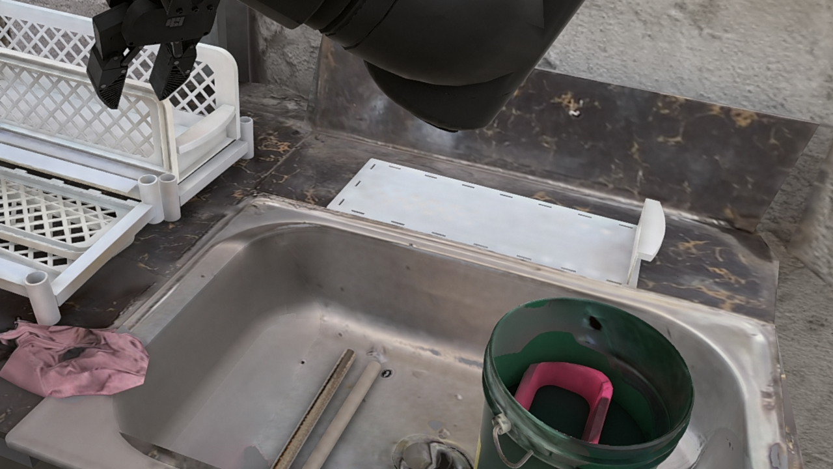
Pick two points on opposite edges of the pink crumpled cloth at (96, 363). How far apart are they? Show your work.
True span ≈ 11.7 cm
Edges: (9, 358), (146, 367)
Span in the image = sqrt((146 - 9)^2 + (367 - 358)^2) = 137 px
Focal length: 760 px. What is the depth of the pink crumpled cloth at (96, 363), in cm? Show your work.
Distance = focal length * true span / span in the image = 760 * 11.7 / 137 = 64.9 cm
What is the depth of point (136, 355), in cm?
67.6
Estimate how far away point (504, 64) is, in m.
0.330
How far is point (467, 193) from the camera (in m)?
0.983
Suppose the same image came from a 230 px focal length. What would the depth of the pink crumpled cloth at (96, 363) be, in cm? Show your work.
Distance = focal length * true span / span in the image = 230 * 11.7 / 137 = 19.6 cm
